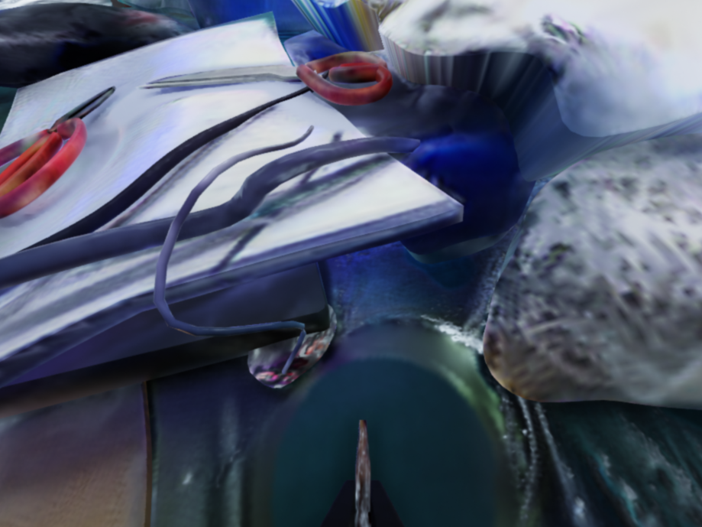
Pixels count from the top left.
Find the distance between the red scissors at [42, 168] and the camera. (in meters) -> That's 0.152 metres.
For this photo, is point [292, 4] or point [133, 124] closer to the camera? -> It's point [133, 124].
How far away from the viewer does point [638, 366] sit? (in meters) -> It's 0.101 metres away.
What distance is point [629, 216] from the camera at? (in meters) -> Approximately 0.105 metres.
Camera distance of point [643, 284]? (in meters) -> 0.095 metres from the camera.
